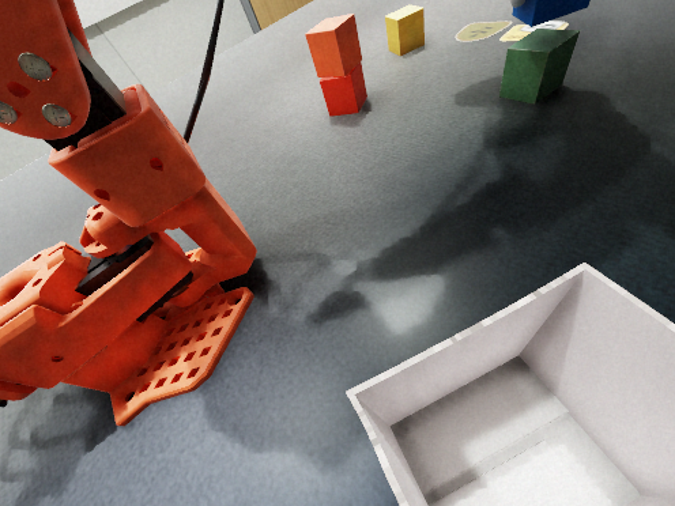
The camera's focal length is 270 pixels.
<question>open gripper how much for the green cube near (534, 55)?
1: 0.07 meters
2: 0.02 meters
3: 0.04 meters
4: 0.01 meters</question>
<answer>3</answer>
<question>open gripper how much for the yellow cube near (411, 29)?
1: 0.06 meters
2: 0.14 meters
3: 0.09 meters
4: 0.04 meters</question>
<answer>4</answer>
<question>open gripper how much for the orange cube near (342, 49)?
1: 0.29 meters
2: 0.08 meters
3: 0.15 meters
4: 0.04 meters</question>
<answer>4</answer>
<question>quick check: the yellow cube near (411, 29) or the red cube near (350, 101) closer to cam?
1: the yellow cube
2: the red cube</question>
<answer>2</answer>
